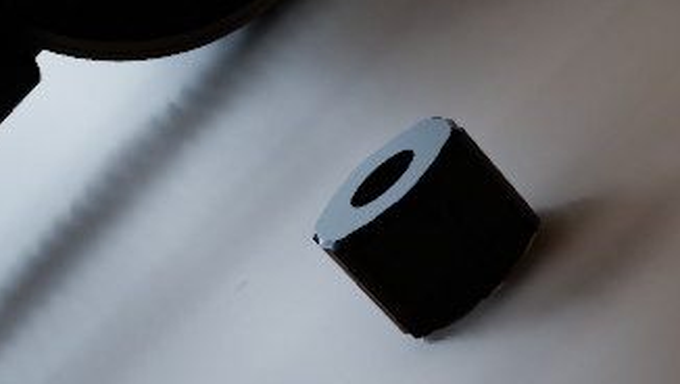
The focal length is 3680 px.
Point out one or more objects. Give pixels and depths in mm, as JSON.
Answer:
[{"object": "small black nut", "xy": [416, 255], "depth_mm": 408}]

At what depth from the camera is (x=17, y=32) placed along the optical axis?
567 millimetres

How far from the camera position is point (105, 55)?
0.57 meters

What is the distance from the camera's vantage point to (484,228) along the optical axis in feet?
1.34

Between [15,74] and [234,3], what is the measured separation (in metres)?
0.04

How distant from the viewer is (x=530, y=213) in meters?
0.41

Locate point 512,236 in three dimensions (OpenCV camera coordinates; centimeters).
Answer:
(1.9, 0.5, 41.1)

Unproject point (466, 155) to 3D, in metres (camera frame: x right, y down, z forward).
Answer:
(0.014, -0.004, 0.410)

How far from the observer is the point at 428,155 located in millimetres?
410

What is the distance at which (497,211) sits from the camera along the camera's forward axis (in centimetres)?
41.1

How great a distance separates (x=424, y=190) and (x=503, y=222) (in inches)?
0.44

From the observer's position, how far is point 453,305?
16.14 inches

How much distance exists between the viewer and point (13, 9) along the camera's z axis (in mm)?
562
